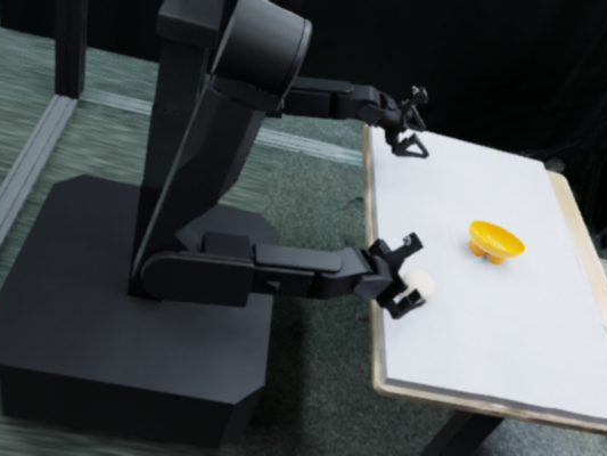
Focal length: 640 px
From where the picture was taken, the orange bowl seen at (x=482, y=244) is about 1.38 metres away.
The range offset of the spot at pixel (x=409, y=167) beyond the spot at pixel (x=208, y=244) is 0.57 metres.
The real-world distance between the orange bowl seen at (x=482, y=244) and the spot at pixel (x=169, y=288) is approximately 0.71 metres.
